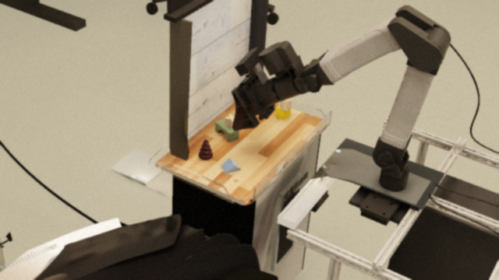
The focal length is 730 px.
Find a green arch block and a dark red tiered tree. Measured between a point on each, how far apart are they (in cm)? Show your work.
Green arch block: pixel (231, 137), depth ≈ 177.2 cm
Dark red tiered tree: pixel (205, 148), depth ≈ 170.1 cm
Difference in the image plane ≈ 6.4 cm
Depth difference = 177.2 - 170.1 = 7.1 cm
Distance = √(difference in the image plane² + depth difference²) = √(6.4² + 7.1²) = 9.6 cm
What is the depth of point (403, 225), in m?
1.555
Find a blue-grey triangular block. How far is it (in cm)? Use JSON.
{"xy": [228, 164], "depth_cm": 168.6}
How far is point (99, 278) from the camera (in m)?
1.420
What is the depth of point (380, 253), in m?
1.472
